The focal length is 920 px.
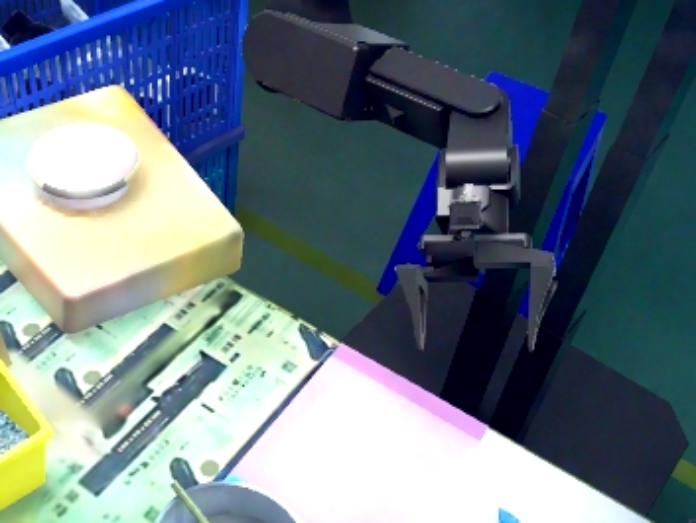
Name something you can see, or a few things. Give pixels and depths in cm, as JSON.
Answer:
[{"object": "tan rectangular block", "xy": [68, 275], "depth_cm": 91.5}]

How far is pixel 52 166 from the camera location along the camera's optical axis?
37.94 inches

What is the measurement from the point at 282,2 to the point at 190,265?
12.30 inches

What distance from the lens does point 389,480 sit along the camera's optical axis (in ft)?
2.926

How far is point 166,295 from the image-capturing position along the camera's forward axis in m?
1.006

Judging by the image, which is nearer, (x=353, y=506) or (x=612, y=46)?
(x=353, y=506)

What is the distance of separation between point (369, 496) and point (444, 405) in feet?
0.458

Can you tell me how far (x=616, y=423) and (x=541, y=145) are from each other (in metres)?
0.710

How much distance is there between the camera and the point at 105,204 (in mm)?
986

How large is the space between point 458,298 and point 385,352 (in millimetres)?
214

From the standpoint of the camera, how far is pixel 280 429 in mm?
915

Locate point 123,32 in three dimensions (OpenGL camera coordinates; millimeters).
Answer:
(-372, 379, -1517)

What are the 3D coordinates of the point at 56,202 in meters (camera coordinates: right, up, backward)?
(-0.312, 0.063, -0.974)

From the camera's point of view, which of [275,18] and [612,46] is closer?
[275,18]

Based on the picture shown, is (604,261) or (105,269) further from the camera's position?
(604,261)

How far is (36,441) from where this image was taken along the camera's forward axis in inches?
30.64

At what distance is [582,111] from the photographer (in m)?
1.134

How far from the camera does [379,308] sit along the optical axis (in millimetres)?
1793
